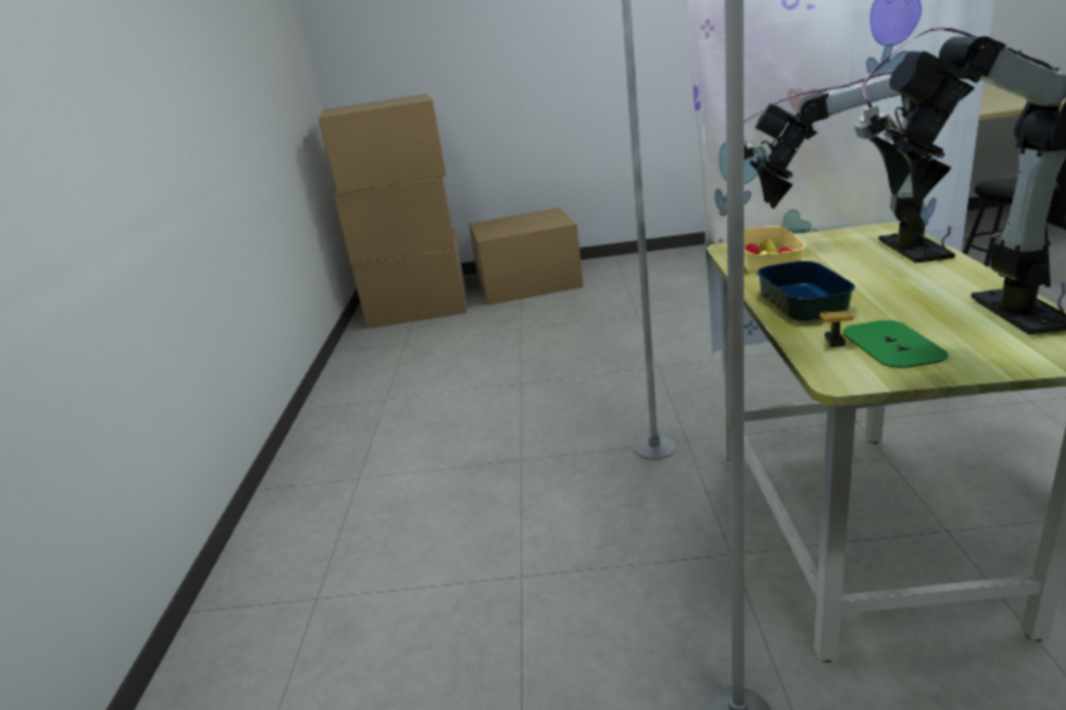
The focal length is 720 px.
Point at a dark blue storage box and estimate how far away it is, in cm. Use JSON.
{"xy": [813, 281], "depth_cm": 180.1}
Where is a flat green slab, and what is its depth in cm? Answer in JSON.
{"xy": [898, 343], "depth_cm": 147.1}
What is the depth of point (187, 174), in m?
2.451
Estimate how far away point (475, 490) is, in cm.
247.8
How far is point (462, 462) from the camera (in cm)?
264.8
